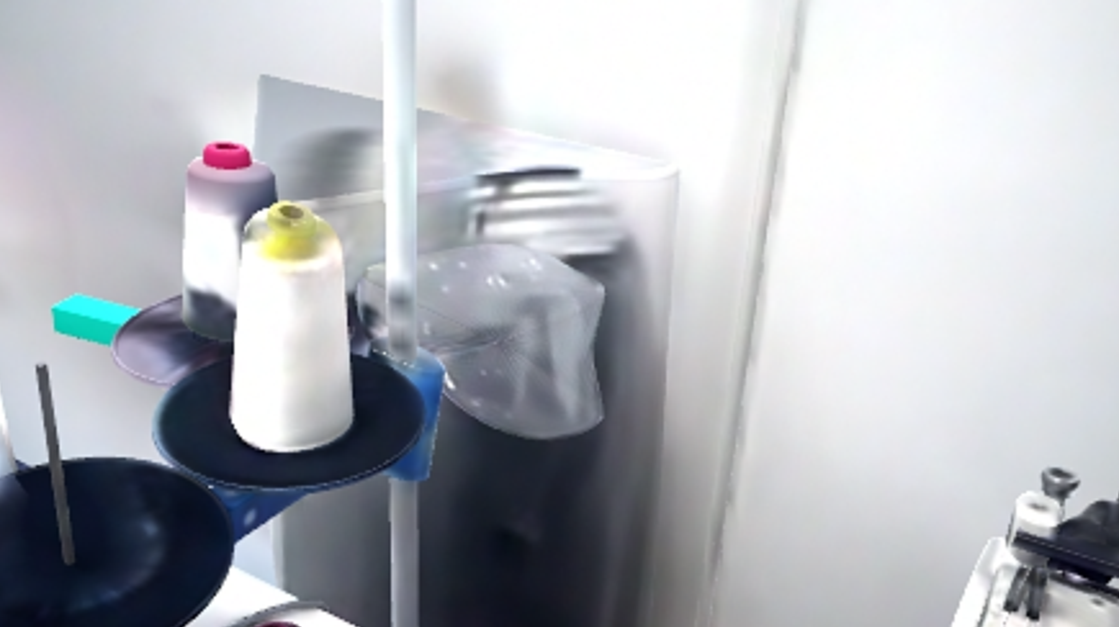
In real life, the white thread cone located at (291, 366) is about 12.7 centimetres long.
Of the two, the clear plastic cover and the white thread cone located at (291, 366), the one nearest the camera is the white thread cone.
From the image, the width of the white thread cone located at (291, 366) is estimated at 5.5 centimetres.
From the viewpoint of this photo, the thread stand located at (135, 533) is 52.6 centimetres away.
